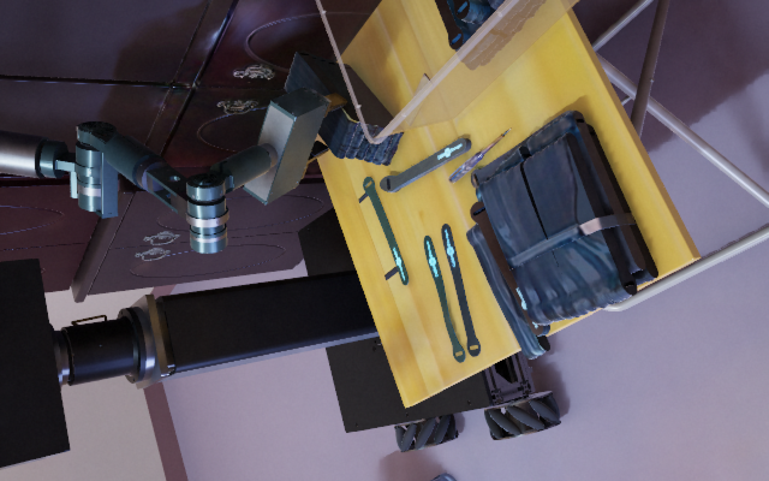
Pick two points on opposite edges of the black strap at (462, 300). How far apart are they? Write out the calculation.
True size: about 20.1 cm
Opposite edges: (443, 225), (476, 355)
Size in pixels = sqrt((476 - 443)^2 + (355 - 225)^2) = 134 px
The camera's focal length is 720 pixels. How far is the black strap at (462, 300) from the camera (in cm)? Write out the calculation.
Distance from the camera = focal length * true size / size in pixels = 720 * 20.1 / 134 = 108.0 cm
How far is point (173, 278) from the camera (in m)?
2.152
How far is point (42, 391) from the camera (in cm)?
111.8
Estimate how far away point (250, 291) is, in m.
1.378
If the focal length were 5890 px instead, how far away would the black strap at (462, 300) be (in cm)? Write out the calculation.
Distance from the camera = focal length * true size / size in pixels = 5890 * 20.1 / 134 = 883.5 cm
